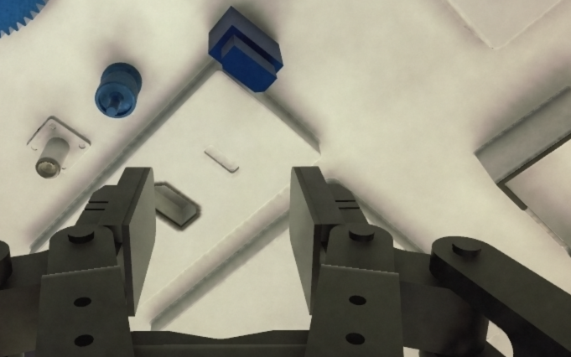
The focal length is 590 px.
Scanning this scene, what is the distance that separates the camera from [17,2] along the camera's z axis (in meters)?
0.169

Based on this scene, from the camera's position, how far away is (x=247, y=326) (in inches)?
10.22

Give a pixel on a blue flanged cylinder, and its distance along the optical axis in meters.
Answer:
[108,98], 0.187 meters

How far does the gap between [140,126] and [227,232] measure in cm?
5.3

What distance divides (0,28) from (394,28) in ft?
0.413

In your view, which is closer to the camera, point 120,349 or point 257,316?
point 120,349

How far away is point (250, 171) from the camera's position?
21.3 centimetres

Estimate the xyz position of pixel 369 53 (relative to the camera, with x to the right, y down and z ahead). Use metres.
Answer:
(0.028, -0.042, 0.200)

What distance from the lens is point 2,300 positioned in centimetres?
10.3

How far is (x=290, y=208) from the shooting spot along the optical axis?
0.161m

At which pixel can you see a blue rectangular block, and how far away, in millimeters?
(241, 52), 168 millimeters

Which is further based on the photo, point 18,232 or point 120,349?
point 18,232

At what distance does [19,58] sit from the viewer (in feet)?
0.622

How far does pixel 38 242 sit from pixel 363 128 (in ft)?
0.446

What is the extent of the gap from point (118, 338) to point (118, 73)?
0.131 m

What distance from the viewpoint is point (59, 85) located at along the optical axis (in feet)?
0.645

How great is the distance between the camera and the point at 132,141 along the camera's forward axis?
0.212 metres

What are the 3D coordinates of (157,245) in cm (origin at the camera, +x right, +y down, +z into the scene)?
(-5.1, 2.6, 23.0)

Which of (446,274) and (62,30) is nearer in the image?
(446,274)
